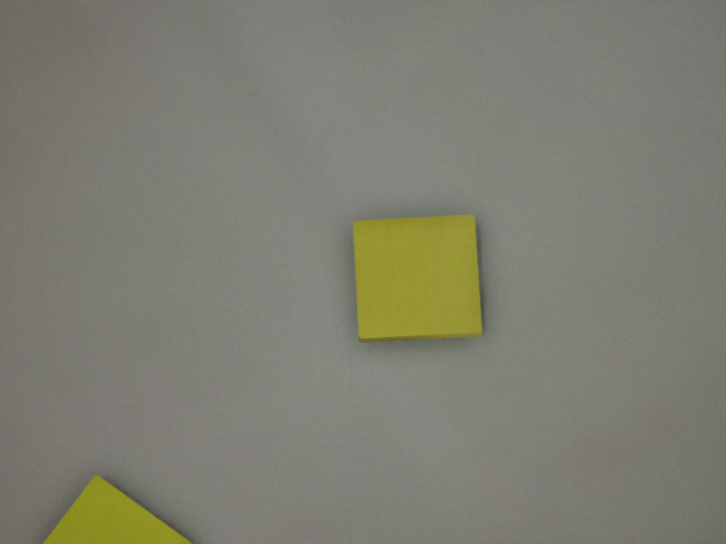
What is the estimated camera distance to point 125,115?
1.771 ft

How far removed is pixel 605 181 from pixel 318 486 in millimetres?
88

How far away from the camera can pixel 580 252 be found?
0.530 metres

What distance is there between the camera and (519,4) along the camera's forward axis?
0.545 m

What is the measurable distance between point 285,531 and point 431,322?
5.2cm

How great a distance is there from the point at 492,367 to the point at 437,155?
4.7 cm

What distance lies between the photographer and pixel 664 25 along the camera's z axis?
54.3cm

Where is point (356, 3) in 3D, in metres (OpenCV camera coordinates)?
(-0.001, -0.058, 0.546)

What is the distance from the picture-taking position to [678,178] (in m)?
0.534

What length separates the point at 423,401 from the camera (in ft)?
1.712

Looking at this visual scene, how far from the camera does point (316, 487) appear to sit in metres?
0.517

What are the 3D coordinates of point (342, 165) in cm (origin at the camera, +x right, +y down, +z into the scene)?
(-0.4, -2.2, 53.6)

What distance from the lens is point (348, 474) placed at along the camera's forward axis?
51.8 centimetres
